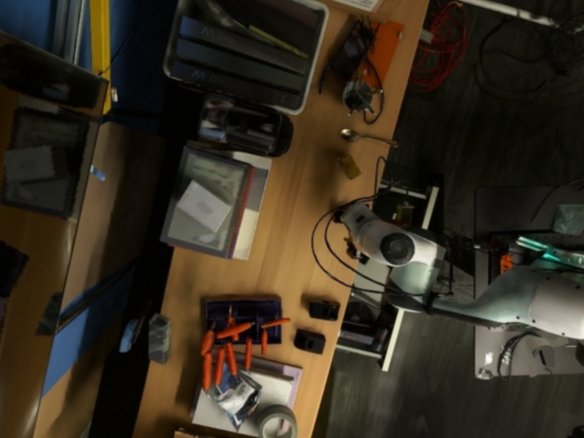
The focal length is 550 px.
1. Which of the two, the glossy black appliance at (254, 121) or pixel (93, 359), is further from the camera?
That would be pixel (93, 359).
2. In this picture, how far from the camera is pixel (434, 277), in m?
Looks like 1.20m.
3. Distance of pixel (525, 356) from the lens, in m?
That's 1.74m.
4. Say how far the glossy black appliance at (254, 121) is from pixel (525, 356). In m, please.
It's about 1.14m.
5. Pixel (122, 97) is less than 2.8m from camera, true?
Yes.
